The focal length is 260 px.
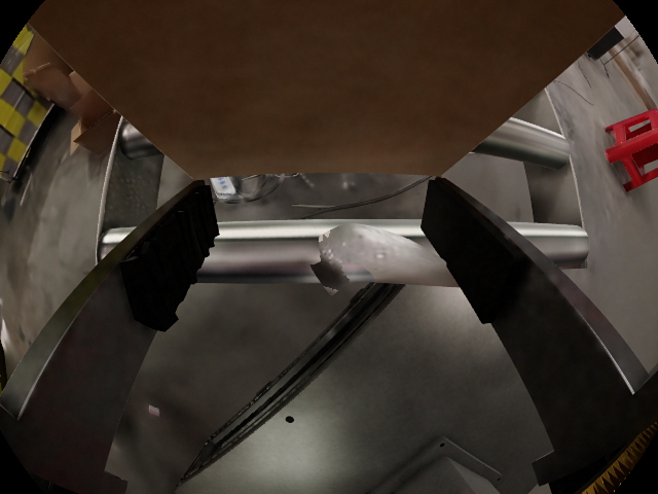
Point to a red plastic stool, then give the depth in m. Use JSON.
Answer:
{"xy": [607, 155], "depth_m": 0.785}

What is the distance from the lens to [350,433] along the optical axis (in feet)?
0.77

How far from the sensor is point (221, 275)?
9.6cm

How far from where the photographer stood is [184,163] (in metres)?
0.08

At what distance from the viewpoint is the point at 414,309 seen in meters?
0.25

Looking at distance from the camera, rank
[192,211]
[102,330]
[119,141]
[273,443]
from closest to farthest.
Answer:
[102,330]
[192,211]
[119,141]
[273,443]

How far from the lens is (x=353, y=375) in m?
0.24

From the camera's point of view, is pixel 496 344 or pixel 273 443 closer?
pixel 273 443

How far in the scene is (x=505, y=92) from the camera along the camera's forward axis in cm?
4.4

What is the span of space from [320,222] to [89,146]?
1.01m

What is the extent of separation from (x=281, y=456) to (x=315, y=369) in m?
0.12

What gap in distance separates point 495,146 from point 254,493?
16.88 inches

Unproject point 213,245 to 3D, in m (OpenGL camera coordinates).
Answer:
(-0.038, 0.001, -0.078)

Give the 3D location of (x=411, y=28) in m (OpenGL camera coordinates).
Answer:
(0.014, 0.037, -0.032)

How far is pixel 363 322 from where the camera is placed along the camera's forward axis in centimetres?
27.6

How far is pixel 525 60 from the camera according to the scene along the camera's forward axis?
3.2 centimetres

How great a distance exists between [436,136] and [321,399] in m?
0.26

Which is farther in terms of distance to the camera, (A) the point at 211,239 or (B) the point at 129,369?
(A) the point at 211,239
